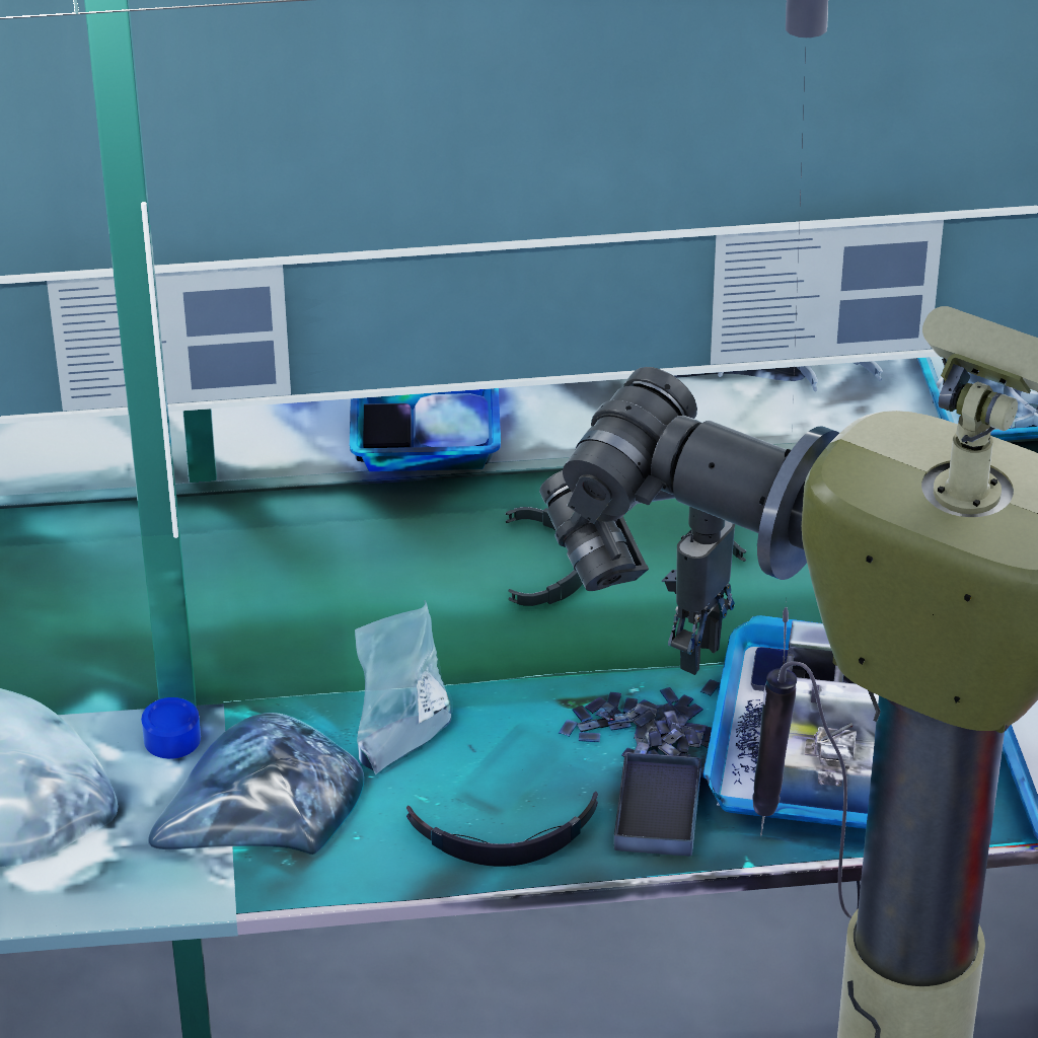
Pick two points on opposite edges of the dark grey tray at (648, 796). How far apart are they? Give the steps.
Physical span ≈ 10.0 cm
Edge pixels: (618, 799), (697, 808)
Span in the image = √((697 - 618)² + (808 - 799)²) = 80 px
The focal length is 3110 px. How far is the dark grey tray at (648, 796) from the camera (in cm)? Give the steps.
Depth = focal length × physical span / span in the image = 3110 × 10.0 / 80 = 388.8 cm
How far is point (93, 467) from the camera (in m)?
4.475
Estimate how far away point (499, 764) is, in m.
4.005
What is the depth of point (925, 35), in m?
3.819
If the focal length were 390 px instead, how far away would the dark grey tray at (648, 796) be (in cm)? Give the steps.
Depth = focal length × physical span / span in the image = 390 × 10.0 / 80 = 48.8 cm
